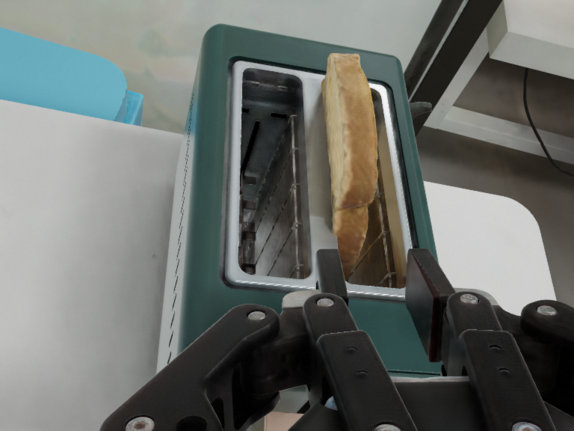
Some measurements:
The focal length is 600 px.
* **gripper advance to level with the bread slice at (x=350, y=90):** 0.093 m
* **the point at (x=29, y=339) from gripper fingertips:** 0.273 m
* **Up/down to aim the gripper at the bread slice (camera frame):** up
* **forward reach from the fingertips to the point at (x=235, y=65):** 0.158 m
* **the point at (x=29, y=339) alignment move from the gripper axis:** 0.195 m to the left, 0.116 m down
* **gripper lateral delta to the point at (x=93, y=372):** 0.153 m to the left
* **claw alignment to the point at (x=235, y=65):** 0.057 m to the left, 0.056 m up
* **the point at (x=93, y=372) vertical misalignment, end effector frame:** 0.135 m down
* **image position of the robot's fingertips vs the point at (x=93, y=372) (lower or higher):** higher
